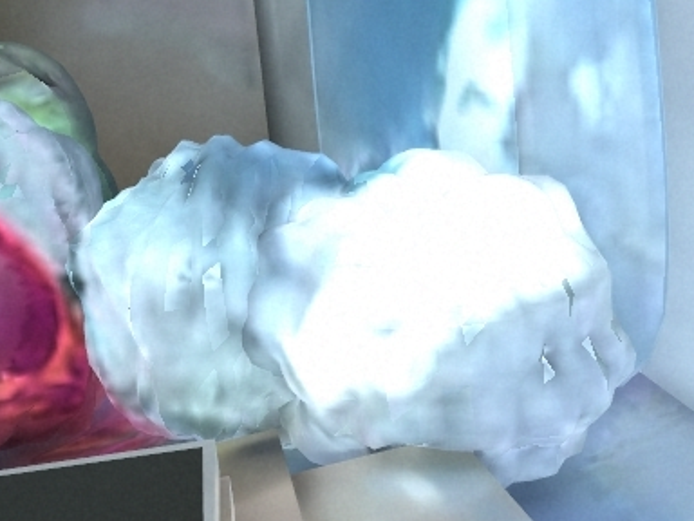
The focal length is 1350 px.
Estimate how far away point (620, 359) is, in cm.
34.9
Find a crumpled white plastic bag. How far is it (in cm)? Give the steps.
Position in the image: (187, 333)
Edge pixels: (65, 265), (628, 337)
Size in the image = sqrt((628 - 65)^2 + (337 - 265)^2) = 568 px
Physical size: about 16.1 cm
Depth = focal length * physical size / size in the image = 1350 * 16.1 / 568 = 38.3 cm
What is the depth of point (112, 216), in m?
0.389
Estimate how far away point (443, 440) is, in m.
0.332
